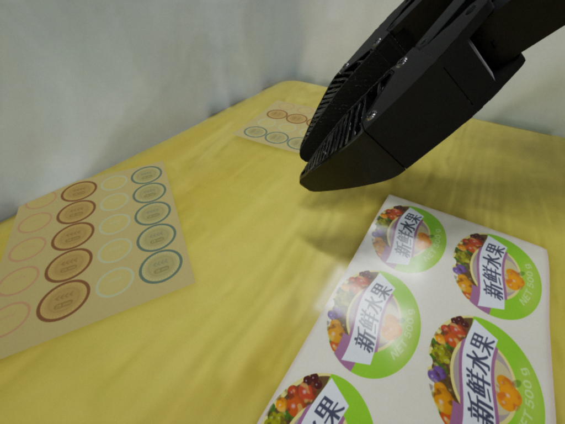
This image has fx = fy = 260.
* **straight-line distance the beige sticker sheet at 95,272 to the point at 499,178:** 35 cm.
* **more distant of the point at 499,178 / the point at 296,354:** The point at 499,178.
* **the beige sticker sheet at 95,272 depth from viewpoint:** 17 cm.
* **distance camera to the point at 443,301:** 16 cm.
